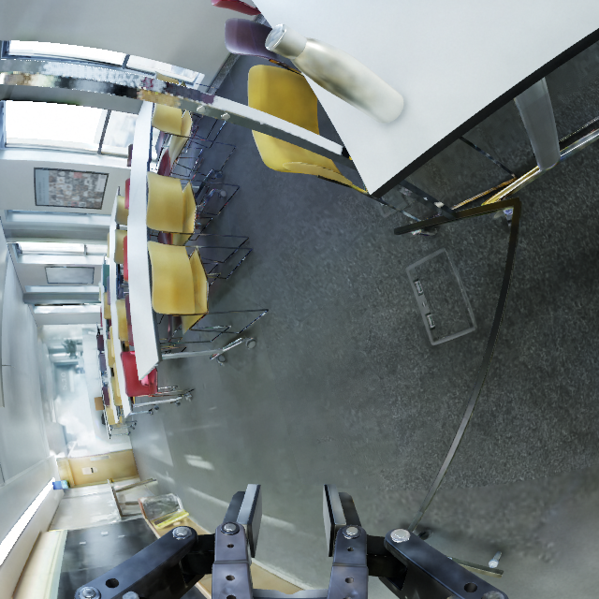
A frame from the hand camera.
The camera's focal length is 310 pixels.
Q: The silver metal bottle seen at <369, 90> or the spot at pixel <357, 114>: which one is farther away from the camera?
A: the spot at pixel <357, 114>
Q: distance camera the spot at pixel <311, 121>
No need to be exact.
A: about 35 inches
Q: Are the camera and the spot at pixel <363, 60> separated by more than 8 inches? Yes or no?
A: yes
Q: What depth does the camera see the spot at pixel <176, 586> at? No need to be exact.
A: about 3 inches
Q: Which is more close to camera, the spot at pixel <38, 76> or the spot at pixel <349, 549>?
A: the spot at pixel <349, 549>
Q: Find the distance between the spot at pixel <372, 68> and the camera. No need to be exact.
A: about 18 inches
